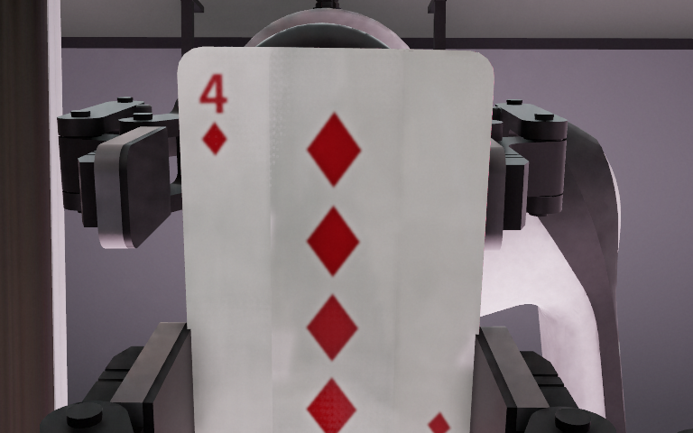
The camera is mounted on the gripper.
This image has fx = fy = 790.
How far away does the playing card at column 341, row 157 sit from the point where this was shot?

It's 14.4 centimetres away.

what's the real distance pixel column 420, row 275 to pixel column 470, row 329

They're about 1.4 centimetres apart.

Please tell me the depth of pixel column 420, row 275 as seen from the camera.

14.9 centimetres from the camera.

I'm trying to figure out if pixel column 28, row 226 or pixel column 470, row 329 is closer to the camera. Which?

Pixel column 470, row 329 is nearer the lens.

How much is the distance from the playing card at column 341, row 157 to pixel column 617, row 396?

32.7 centimetres or so.

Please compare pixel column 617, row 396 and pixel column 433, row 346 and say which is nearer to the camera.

pixel column 433, row 346

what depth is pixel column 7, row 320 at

Approximately 103.4 centimetres.

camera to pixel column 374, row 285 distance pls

Its depth is about 15.1 centimetres.

